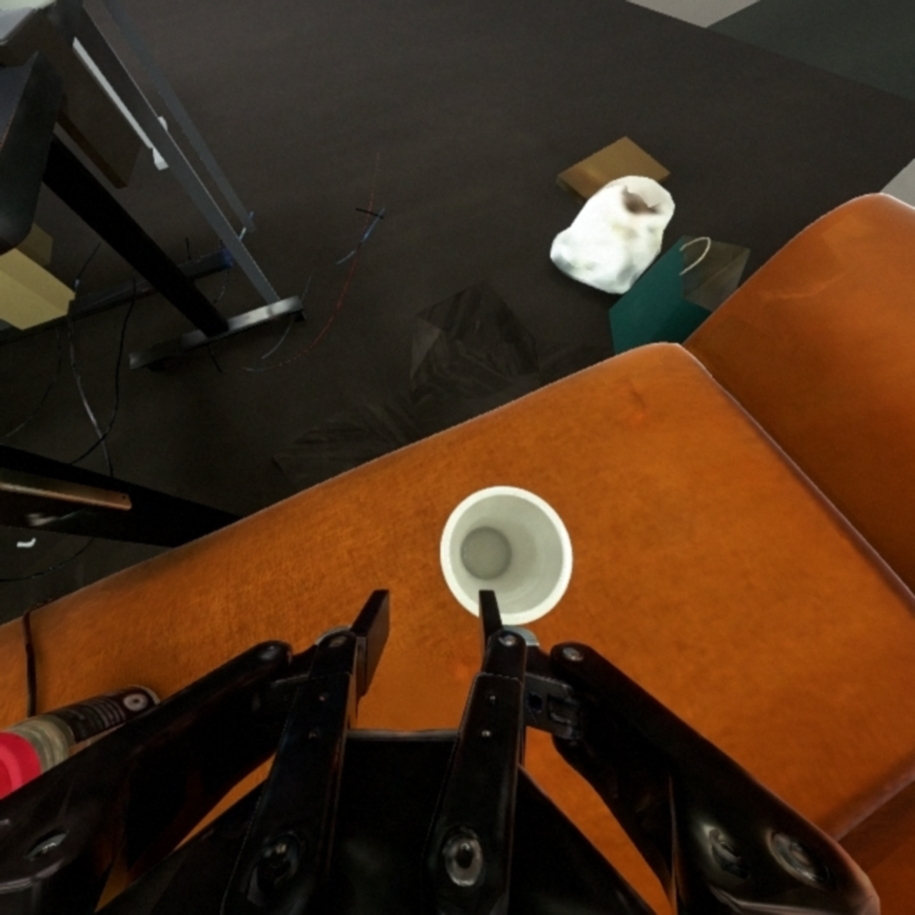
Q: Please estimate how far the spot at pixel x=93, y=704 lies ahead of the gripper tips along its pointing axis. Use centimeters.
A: 12.8 centimeters
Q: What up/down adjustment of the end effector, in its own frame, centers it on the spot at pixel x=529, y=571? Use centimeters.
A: 2.6 centimeters down
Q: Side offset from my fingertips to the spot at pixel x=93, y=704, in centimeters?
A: 31.8 centimeters to the left
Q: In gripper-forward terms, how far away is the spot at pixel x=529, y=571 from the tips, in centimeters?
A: 11.8 centimeters
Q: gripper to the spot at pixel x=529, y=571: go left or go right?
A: right
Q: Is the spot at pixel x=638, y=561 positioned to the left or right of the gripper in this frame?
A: right
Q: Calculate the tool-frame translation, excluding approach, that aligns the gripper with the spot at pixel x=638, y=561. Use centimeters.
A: 22.1 centimeters to the right and 4.5 centimeters down
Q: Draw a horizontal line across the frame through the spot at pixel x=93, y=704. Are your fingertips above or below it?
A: above
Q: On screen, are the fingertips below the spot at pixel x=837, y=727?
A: no
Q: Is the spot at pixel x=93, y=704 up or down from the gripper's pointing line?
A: down
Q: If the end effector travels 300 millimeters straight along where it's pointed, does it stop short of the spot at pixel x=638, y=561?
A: no
